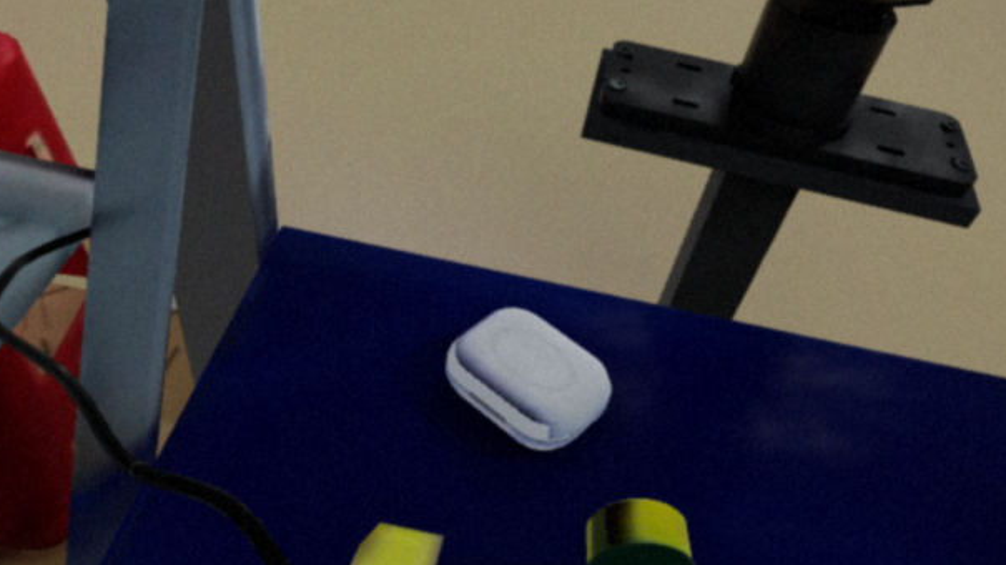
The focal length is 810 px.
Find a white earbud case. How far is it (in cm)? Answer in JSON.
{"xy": [559, 381], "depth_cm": 29.7}
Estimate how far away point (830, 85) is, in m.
0.40
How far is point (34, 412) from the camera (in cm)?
87.9
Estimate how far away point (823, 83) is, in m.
0.40
